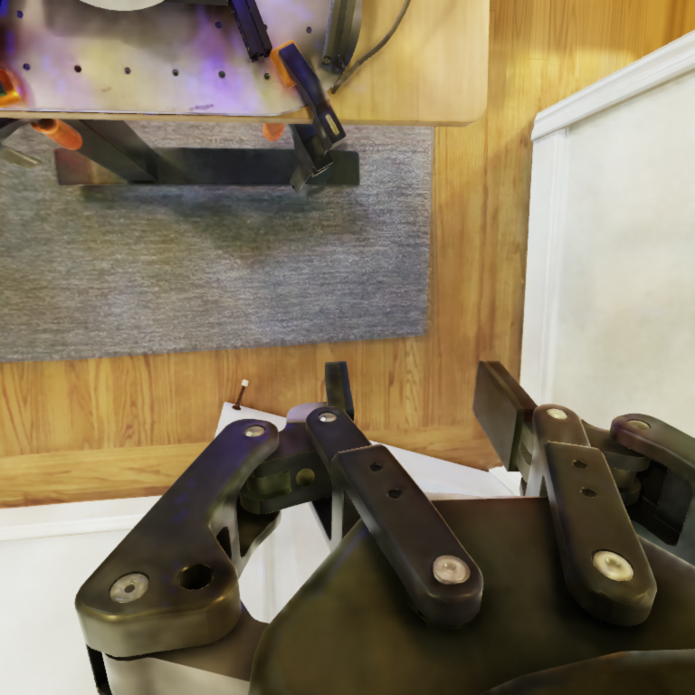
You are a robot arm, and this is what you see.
- camera-to-spot at pixel 25,400 distance: 45.9 inches.
- camera-to-spot at pixel 633,73 distance: 36.5 inches.
- camera-to-spot at pixel 525,603 distance: 2.9 inches.
- camera-to-spot at pixel 663,623 distance: 2.8 inches.
